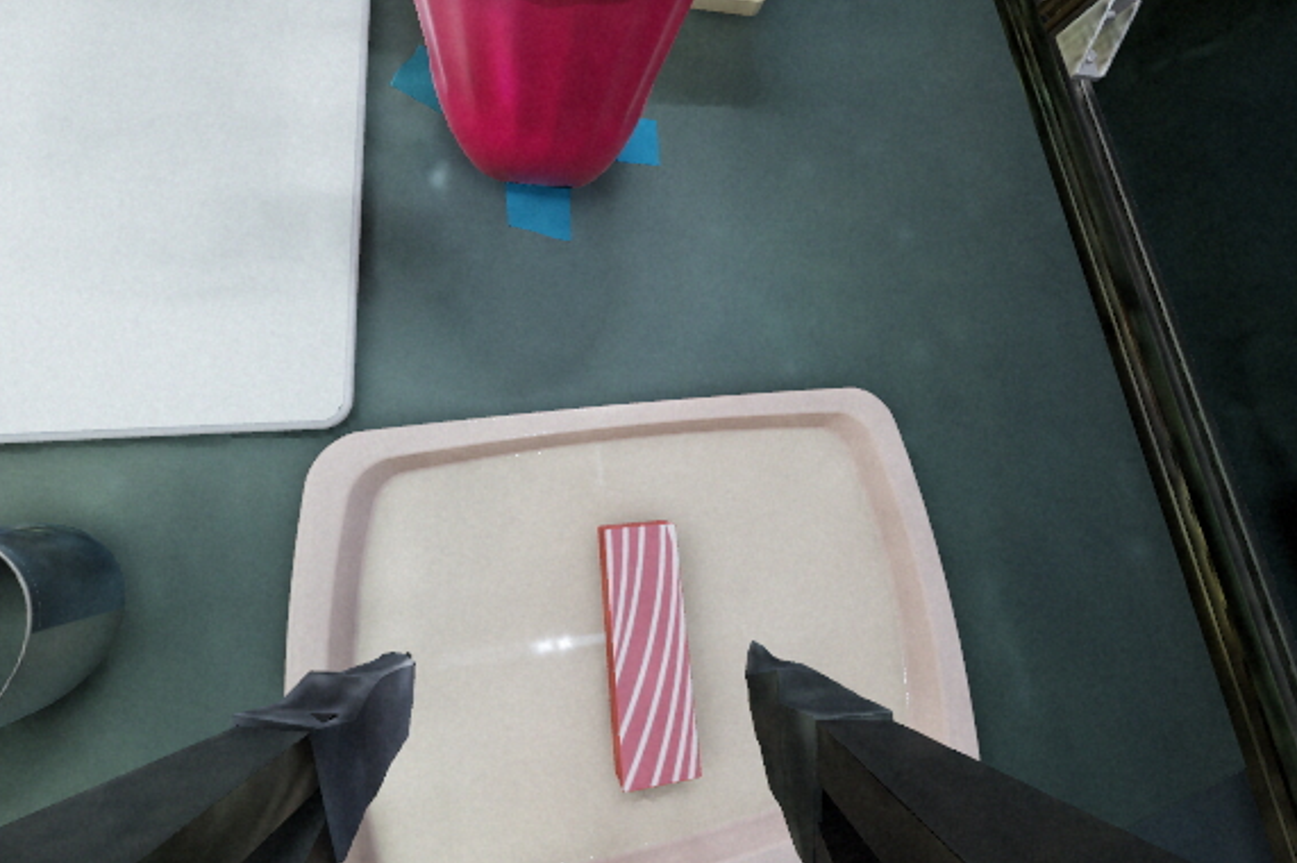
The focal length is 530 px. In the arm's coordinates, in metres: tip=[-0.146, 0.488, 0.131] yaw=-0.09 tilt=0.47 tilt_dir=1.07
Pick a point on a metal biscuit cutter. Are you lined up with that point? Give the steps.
Metal biscuit cutter: at (69, 612)
Where the gripper would land: (542, 597)
Offset right in the picture ≈ -0.123 m
Offset up in the picture ≈ 0.003 m
Picture right, in the arm's axes = (cos(yaw), sin(yaw)) = (cos(-0.09), sin(-0.09)) = (0.996, -0.090)
Picture up, in the arm's axes = (-sin(yaw), cos(yaw)) = (0.090, 0.996)
Move = offset right × picture right + offset up × picture up = -0.123 × (0.996, -0.090) + 0.003 × (0.090, 0.996) = (-0.122, 0.014) m
New position = tip + move = (-0.146, 0.488) + (-0.122, 0.014) = (-0.268, 0.502) m
Distance to move = √((-0.122)² + 0.014²) = 0.123 m
Lined up (within 0.02 m)? 0.123 ≥ 0.02, so no
